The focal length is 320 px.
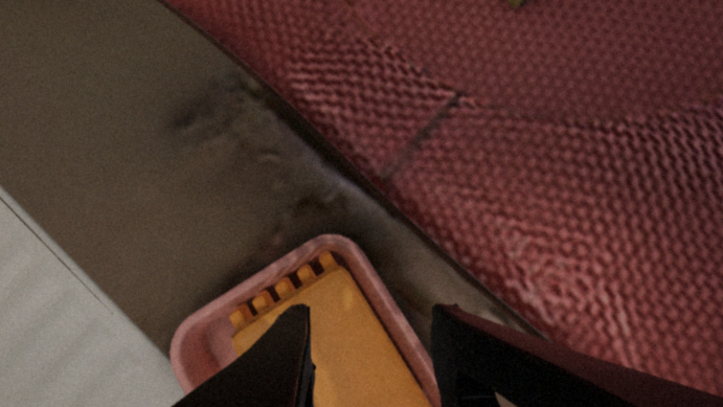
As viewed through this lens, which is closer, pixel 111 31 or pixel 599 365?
pixel 599 365

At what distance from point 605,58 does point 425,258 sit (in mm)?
196

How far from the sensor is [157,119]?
18.0cm

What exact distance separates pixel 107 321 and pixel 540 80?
31.8cm

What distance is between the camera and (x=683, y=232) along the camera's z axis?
0.256 m

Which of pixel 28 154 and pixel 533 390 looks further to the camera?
pixel 28 154

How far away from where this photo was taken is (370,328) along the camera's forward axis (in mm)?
161

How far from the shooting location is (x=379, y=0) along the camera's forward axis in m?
0.236

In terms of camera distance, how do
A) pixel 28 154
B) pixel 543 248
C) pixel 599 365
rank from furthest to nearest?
pixel 543 248, pixel 28 154, pixel 599 365

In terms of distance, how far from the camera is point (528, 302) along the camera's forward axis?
0.780 feet

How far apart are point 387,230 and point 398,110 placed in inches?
3.50

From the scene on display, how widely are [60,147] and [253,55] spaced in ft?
0.457

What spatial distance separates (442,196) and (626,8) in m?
0.190

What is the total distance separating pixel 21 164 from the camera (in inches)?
6.35

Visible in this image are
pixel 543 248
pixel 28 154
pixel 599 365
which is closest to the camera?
pixel 599 365

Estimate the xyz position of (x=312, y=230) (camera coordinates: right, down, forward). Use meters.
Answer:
(-0.033, 0.015, 0.191)

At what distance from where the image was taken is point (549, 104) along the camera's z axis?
0.817 ft

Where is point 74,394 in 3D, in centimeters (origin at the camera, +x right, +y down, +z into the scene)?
(-16.0, 10.5, 15.8)

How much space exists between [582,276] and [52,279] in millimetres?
325

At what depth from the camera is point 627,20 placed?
0.262 m

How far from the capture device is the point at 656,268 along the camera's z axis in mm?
251

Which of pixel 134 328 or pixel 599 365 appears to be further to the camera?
pixel 134 328

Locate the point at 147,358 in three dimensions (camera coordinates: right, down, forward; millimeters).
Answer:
(-122, 86, 166)
